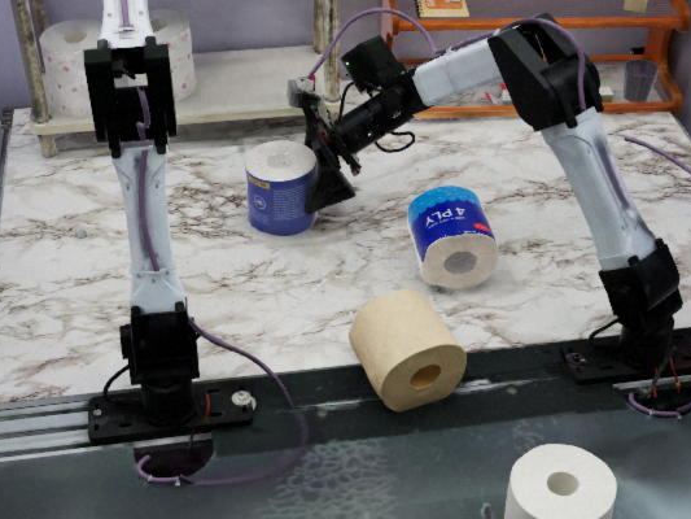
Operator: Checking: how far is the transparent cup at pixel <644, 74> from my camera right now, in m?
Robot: Approx. 1.99 m
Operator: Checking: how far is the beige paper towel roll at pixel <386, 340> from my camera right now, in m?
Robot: Approx. 1.41 m
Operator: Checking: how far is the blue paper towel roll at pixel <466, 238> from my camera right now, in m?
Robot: Approx. 1.56 m
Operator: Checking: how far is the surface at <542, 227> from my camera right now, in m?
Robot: Approx. 1.73 m
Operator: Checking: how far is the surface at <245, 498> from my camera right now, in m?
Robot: Approx. 1.34 m
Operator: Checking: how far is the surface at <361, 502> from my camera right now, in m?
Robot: Approx. 1.33 m
